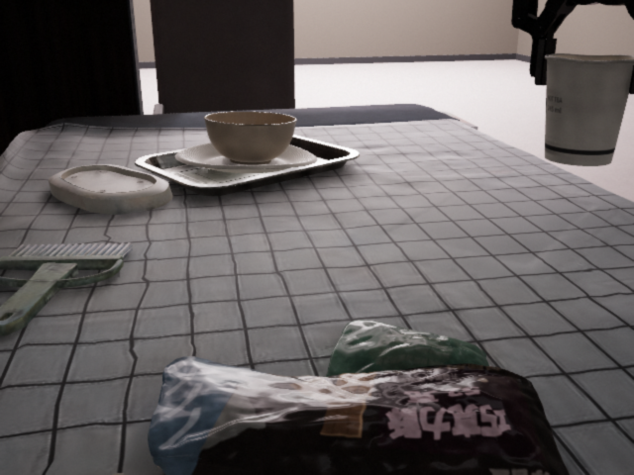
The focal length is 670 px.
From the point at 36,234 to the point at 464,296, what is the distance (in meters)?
0.405

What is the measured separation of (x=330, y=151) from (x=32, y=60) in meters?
0.657

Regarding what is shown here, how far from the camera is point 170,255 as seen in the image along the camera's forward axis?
593mm

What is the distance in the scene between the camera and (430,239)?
0.631 m

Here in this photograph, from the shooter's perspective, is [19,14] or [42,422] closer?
[42,422]

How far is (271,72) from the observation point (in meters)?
2.022

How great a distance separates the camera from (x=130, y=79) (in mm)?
1315

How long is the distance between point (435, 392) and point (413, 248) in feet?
0.894

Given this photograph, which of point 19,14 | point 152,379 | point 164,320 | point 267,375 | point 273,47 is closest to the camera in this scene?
point 267,375

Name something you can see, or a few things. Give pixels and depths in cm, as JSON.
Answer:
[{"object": "green brush", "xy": [59, 272], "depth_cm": 53.8}, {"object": "white oval soap dish", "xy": [90, 188], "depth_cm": 74.4}, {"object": "beige bowl", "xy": [232, 134], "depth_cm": 79.6}, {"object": "white paper cup", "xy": [571, 97], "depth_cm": 52.3}]

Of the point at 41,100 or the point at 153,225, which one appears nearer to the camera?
the point at 153,225

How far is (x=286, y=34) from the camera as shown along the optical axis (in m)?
1.991

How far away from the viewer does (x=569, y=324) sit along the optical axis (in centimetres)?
47.4

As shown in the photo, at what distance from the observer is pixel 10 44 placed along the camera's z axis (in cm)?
120.2

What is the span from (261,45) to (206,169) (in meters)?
1.225

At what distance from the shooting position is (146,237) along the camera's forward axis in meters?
0.635

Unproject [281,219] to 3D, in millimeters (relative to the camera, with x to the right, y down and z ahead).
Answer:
(-36, -19, 685)

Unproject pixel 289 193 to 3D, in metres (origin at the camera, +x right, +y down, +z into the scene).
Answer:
(-0.031, -0.051, 0.771)
